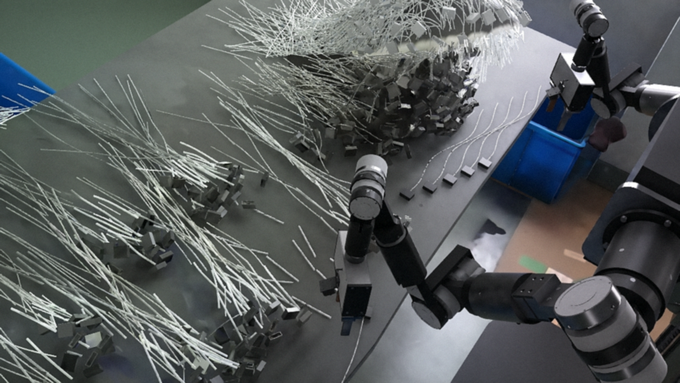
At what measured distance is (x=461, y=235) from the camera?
275.9cm

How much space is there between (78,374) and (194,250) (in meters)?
0.35

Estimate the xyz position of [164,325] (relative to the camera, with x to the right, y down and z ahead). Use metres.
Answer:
(-0.338, 0.258, 1.381)

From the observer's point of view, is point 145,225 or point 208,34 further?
point 208,34

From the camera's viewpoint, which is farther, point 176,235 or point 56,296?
point 176,235

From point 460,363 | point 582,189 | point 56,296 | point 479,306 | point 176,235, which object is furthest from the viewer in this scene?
point 582,189

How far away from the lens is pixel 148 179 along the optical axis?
1630 mm

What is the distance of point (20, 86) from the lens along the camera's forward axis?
191.0 centimetres

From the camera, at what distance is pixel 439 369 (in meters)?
2.32

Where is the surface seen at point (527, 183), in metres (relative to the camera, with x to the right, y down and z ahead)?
(0.767, -0.034, 2.933)

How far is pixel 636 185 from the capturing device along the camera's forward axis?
1.21 m

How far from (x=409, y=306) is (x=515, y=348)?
1.698ft

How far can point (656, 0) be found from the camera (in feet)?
8.83

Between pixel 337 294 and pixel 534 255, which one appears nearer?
pixel 337 294

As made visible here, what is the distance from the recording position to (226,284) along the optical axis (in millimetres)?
1472

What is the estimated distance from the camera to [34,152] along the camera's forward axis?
163.7 cm

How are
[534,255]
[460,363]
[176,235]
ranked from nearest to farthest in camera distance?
1. [176,235]
2. [460,363]
3. [534,255]

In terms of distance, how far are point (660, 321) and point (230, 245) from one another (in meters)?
1.79

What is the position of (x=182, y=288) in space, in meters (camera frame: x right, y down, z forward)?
(-0.318, 0.196, 1.446)

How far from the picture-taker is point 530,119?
2066 mm

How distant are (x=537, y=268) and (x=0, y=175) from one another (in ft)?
6.18

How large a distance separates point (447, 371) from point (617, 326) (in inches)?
52.79

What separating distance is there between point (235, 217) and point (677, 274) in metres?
0.90
